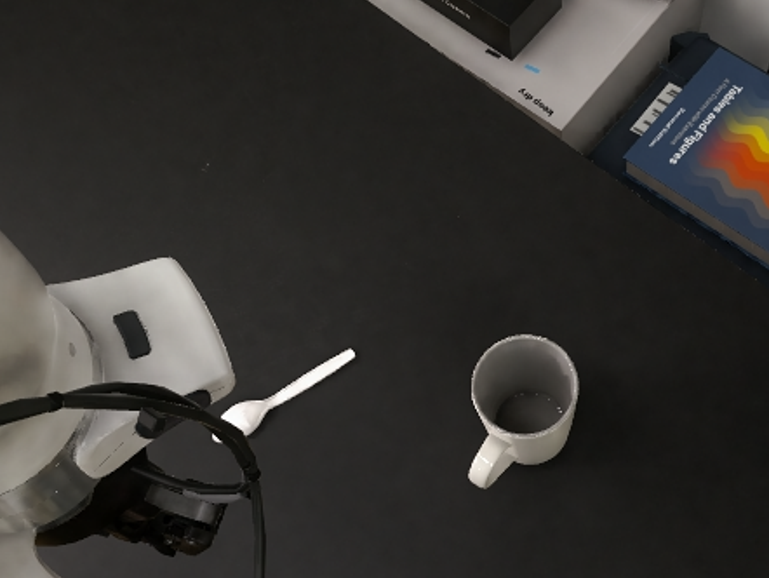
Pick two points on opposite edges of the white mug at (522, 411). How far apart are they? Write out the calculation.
Actual span ≈ 7.6 cm
Endpoints: (476, 410), (573, 414)
Span in pixels = √((573 - 476)² + (414 - 410)²) = 97 px
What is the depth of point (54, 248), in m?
1.147
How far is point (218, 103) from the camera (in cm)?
120.7
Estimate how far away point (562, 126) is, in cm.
140.7
